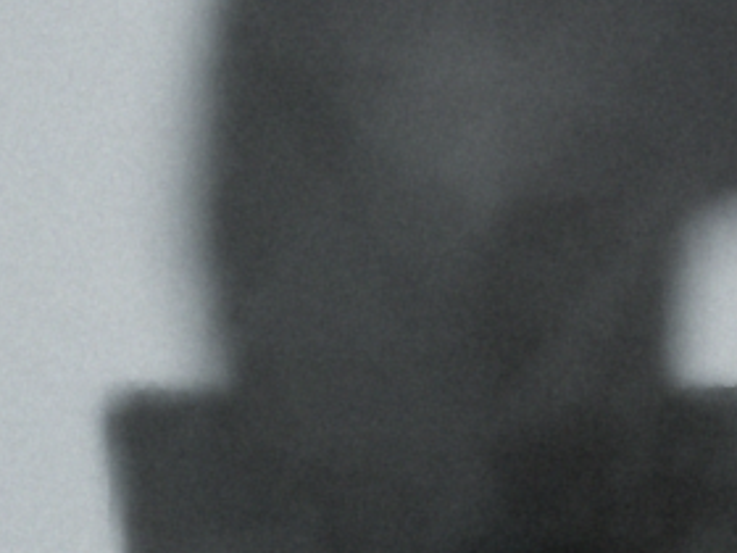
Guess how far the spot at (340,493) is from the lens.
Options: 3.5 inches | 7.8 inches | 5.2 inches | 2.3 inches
3.5 inches
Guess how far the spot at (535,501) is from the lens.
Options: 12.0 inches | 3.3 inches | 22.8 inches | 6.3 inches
3.3 inches
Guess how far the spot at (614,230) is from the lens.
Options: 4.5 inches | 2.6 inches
2.6 inches
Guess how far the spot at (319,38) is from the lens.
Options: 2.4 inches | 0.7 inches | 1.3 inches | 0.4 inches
2.4 inches
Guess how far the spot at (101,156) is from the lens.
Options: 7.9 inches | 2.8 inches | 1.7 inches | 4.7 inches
2.8 inches
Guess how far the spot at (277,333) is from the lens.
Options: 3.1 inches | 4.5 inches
3.1 inches
